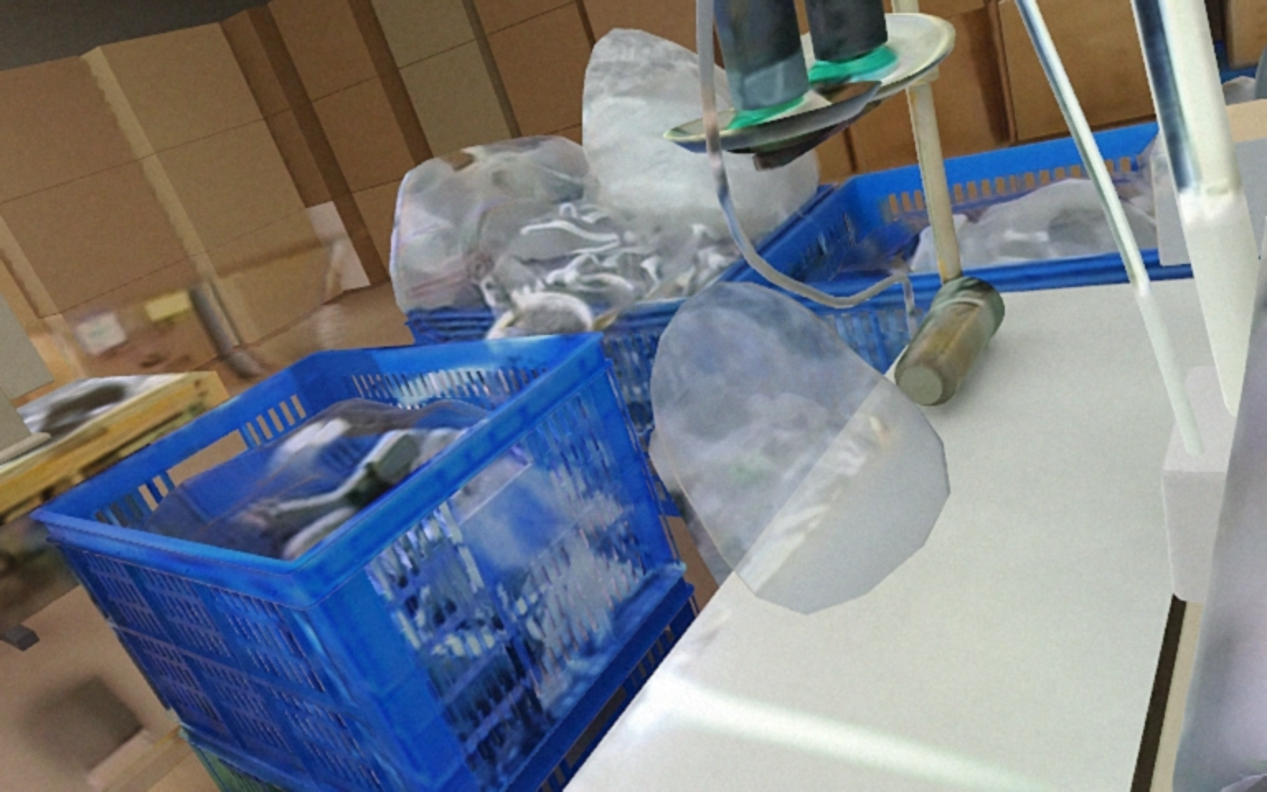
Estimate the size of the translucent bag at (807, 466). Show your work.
True span ≈ 17.1 cm
Edges: (676, 312), (894, 569)
Span in the image = √((894 − 676)² + (569 − 312)²) = 337 px
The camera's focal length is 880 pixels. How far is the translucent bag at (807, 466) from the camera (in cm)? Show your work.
Distance from the camera = focal length × true span / span in the image = 880 × 17.1 / 337 = 44.7 cm
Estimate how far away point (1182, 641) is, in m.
0.359
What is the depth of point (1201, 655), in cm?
8.2
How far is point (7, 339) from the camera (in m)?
1.252
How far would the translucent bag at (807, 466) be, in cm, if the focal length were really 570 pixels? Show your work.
Distance from the camera = focal length × true span / span in the image = 570 × 17.1 / 337 = 28.9 cm
